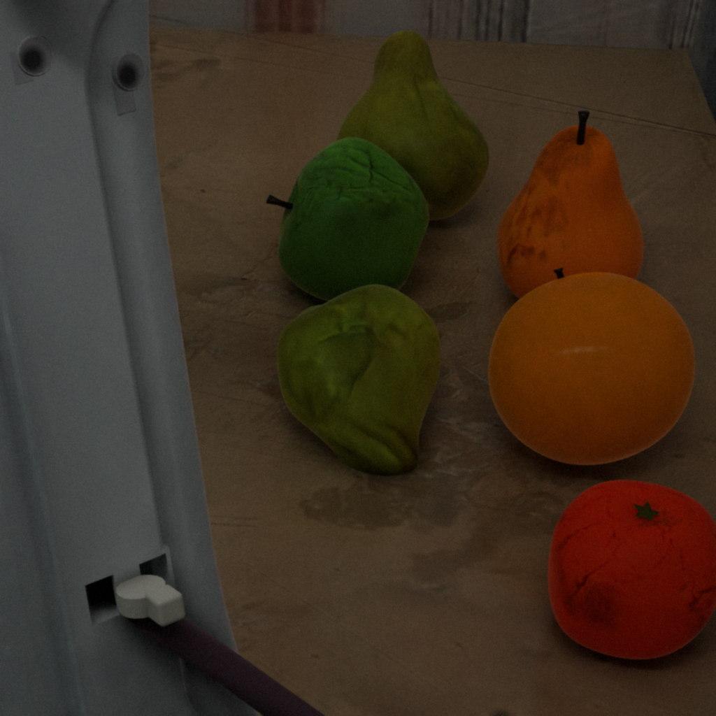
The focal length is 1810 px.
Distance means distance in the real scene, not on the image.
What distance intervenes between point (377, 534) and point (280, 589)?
0.048m

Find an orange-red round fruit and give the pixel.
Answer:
(626,584)

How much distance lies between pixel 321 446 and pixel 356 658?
0.124 meters

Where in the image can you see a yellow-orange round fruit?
[637, 357]

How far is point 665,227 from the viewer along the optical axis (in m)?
0.891

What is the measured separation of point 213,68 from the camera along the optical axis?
3.369 feet

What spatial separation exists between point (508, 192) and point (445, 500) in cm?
26.3

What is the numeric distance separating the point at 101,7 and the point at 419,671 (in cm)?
37.7

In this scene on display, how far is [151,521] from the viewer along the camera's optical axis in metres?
0.302

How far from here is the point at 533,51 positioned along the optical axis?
1.069 meters

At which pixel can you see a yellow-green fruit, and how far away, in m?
[337, 349], 0.694 m

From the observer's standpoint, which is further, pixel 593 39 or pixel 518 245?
pixel 593 39

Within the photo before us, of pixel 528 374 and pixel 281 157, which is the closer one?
pixel 528 374

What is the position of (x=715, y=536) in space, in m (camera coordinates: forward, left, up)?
(0.612, -0.121, -0.060)

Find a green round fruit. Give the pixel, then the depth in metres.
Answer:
(346, 242), 0.779 metres

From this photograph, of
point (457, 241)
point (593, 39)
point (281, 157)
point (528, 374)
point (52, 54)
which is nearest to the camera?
point (52, 54)

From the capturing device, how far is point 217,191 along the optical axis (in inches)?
35.44

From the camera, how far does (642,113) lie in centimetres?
100.3

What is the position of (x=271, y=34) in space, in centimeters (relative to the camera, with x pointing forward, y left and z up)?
(107.2, 5.1, 19.1)

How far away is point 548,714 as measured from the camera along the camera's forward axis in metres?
0.599

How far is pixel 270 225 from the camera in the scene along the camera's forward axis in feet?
2.866
